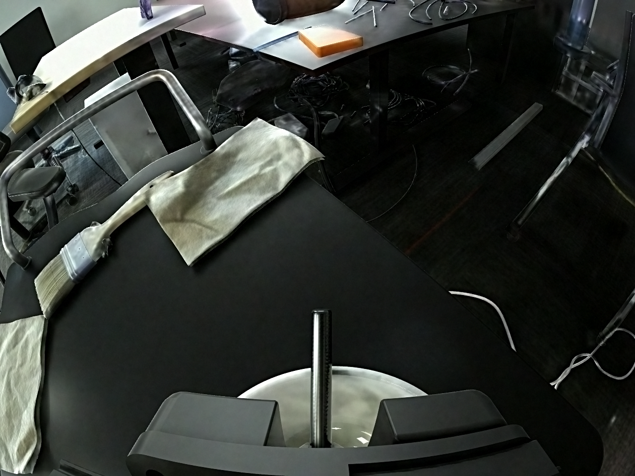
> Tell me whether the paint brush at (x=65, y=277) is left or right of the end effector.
Left
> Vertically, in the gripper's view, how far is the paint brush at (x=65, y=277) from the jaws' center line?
Up by 3.9 cm
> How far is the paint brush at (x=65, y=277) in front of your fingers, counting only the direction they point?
12.6 cm
